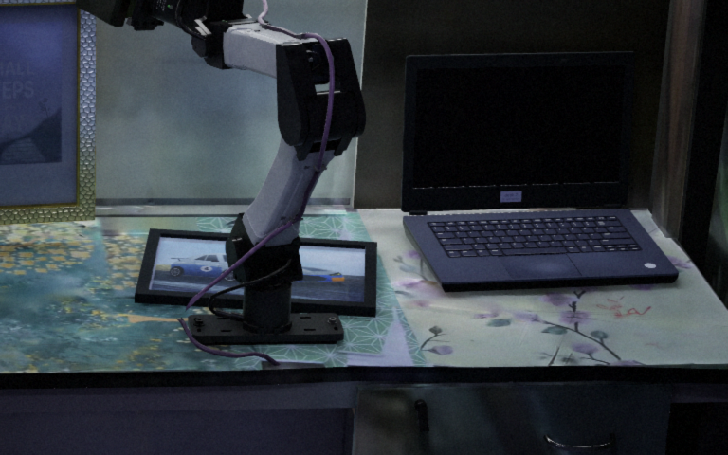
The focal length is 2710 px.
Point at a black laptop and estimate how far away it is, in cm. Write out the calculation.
Position in the image: (469, 152)
Edges: (401, 174), (629, 165)
Size in the image = sqrt((629 - 401)^2 + (174 - 165)^2) = 228 px
Real size: about 34.4 cm
Depth = focal length * real size / size in the image = 2710 * 34.4 / 228 = 408.9 cm
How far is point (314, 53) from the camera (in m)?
3.32
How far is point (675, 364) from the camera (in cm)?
355.0
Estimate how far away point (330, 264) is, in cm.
377.8
